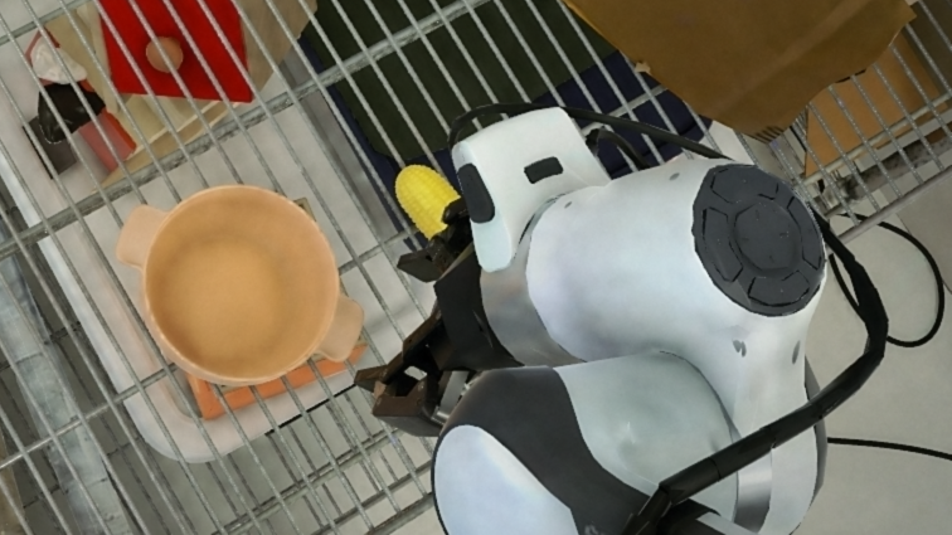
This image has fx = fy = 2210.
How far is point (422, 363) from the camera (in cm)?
120.1
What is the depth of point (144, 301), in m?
1.29
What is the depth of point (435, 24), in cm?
147.9
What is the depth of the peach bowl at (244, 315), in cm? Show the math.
Actual size ≈ 12.1 cm
Edges: (212, 186), (266, 381)
Size in the image = √((266 - 212)² + (381 - 186)²) = 202 px
Depth = focal length × actual size / size in the image = 2210 × 12.1 / 202 = 132.4 cm
